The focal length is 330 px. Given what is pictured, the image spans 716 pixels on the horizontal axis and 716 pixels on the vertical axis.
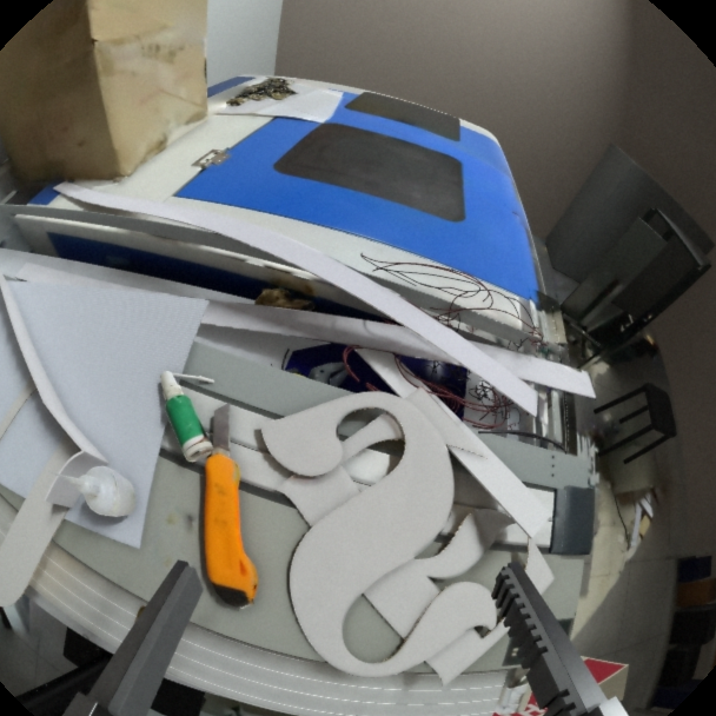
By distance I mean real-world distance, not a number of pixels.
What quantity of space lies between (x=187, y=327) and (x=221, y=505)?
21.6 cm

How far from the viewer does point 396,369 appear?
16.99 inches

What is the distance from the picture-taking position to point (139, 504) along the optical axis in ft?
0.815

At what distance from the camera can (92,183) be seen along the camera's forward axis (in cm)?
56.6

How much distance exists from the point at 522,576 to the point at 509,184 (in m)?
1.185

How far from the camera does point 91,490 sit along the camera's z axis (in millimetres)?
182

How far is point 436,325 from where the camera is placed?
41.3cm

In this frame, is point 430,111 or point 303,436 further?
point 430,111

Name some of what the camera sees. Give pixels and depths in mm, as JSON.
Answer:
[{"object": "orange utility knife", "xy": [218, 510], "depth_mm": 254}, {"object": "green bottle", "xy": [190, 442], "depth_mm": 270}, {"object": "big cardboard box", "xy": [100, 128], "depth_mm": 442}, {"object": "long white strip", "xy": [201, 218], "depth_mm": 443}]

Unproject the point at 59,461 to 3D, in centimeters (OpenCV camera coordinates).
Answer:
(-33.0, 11.2, 23.9)

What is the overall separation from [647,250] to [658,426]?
0.920 metres

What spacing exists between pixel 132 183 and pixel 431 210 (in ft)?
2.399

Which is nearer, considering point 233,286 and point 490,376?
point 490,376

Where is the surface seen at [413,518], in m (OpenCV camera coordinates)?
(0.055, 0.156, 0.288)

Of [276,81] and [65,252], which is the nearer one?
[65,252]

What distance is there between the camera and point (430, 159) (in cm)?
86.0

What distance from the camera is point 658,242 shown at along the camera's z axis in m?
1.040

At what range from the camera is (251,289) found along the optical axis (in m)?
0.556
